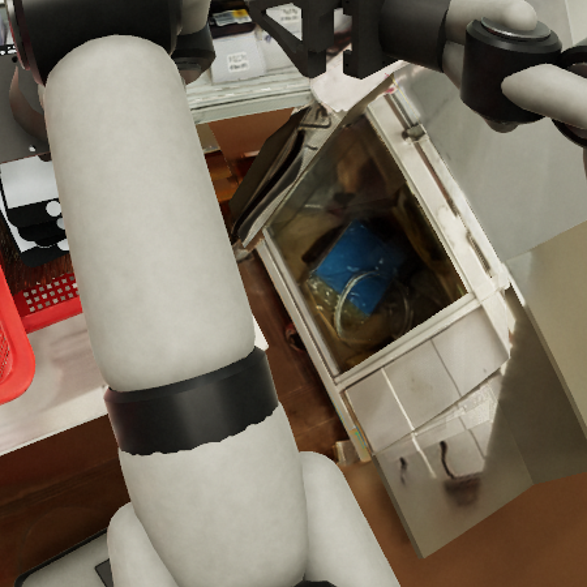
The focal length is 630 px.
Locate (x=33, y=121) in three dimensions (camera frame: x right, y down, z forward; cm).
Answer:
(-14.3, -9.4, 31.7)

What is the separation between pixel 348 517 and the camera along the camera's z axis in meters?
0.229

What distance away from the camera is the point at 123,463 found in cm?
21.9

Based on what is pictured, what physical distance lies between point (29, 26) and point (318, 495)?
0.654 ft

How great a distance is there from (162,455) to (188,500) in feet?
0.058

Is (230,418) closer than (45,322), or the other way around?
(230,418)

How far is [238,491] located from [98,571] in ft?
2.858

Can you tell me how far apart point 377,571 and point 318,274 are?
1.116 meters

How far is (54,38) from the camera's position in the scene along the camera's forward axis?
195 mm

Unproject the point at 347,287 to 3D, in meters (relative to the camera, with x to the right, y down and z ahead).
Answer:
(0.115, -0.012, 1.327)

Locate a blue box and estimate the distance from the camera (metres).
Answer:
[347, 295], 1.341 metres

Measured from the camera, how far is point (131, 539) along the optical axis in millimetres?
217

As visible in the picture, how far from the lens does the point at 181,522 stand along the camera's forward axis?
0.206 m

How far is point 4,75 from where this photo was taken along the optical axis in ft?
1.083

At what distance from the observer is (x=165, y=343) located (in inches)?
7.93

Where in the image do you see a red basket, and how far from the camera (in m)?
(17, 369), 0.404 m

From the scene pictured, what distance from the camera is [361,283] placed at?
4.454 feet
